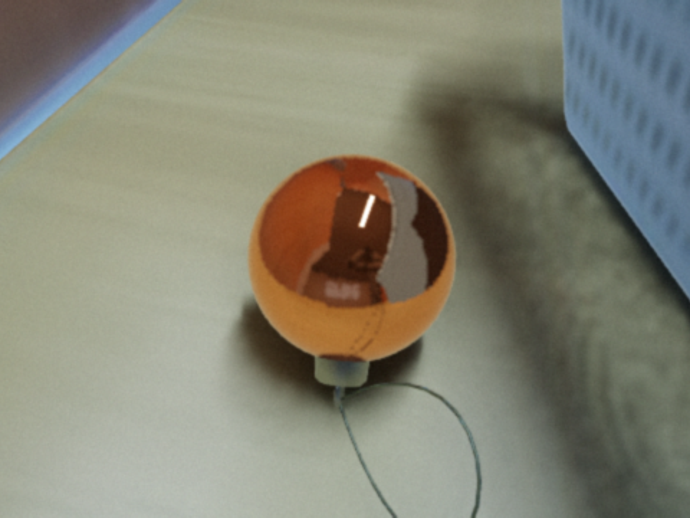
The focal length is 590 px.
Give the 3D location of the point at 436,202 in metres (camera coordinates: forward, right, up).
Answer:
(0.123, 0.019, 0.012)

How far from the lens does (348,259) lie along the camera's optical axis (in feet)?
0.358

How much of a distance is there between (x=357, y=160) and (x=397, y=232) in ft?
0.064

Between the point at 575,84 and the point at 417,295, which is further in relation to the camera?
the point at 575,84

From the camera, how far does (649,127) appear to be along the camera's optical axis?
0.152 meters

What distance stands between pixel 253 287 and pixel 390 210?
0.034 meters

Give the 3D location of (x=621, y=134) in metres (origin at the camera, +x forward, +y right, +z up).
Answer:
(0.167, 0.079, 0.035)

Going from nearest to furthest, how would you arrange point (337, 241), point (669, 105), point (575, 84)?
point (337, 241) → point (669, 105) → point (575, 84)

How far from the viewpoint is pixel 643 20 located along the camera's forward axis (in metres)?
0.143

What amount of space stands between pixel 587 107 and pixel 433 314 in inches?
4.15

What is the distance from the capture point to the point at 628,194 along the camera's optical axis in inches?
6.76

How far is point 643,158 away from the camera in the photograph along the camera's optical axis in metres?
0.158

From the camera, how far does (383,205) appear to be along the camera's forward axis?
0.369 ft

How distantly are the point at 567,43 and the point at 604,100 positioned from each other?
2.9 centimetres

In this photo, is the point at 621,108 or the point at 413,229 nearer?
the point at 413,229

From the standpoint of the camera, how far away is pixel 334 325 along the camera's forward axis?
4.47 inches

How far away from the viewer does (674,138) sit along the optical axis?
141 millimetres
